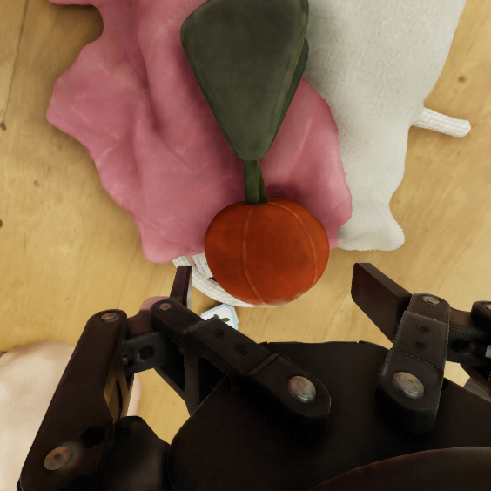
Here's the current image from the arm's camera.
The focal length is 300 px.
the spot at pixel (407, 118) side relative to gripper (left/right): right
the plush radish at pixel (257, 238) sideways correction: 0.5cm to the left
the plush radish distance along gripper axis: 0.6cm
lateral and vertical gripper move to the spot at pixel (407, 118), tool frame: 8.8cm to the right, 8.4cm up
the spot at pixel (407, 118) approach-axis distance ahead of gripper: 3.1cm
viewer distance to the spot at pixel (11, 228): 24.2cm
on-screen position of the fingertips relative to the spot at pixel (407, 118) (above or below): below
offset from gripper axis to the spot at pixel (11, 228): 19.4cm to the left, 0.1cm up
